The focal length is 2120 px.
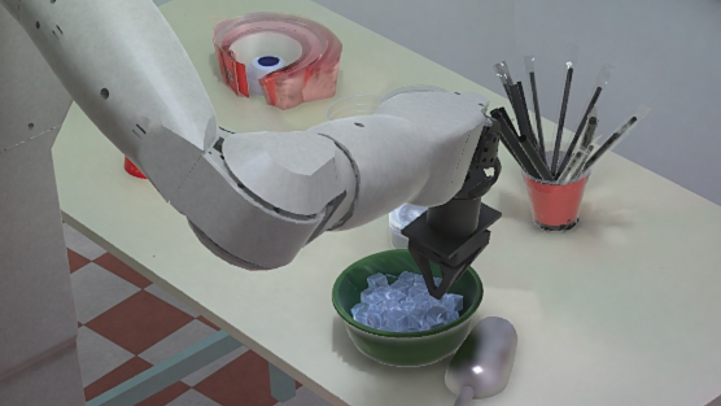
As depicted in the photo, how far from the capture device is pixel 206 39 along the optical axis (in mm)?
3119

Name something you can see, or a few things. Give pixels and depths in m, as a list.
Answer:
- silver metal ice scoop (485, 363): 2.382 m
- black straw (518, 103): 2.634 m
- red straw cup (553, 208): 2.621 m

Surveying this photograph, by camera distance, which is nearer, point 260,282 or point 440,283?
point 440,283

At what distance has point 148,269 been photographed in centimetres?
262.8

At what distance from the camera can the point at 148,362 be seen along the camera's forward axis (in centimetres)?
369.4

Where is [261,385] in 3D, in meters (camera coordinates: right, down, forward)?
(-0.169, 0.312, 3.623)

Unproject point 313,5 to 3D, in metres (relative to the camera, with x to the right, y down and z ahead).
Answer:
(-0.071, -0.297, 3.192)

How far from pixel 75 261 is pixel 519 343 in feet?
5.470

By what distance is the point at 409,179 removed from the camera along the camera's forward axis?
2066 millimetres

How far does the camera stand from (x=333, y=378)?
7.953 feet

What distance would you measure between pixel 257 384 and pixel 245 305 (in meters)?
1.091

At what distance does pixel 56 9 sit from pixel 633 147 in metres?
2.228

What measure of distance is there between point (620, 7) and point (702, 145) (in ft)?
0.969

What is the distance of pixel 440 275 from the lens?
2.515 m

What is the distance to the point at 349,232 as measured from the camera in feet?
8.769

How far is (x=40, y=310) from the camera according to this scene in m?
2.499

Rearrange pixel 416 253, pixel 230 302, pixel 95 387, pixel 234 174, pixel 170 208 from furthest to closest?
pixel 95 387 → pixel 170 208 → pixel 230 302 → pixel 416 253 → pixel 234 174

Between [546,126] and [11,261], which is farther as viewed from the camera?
[546,126]
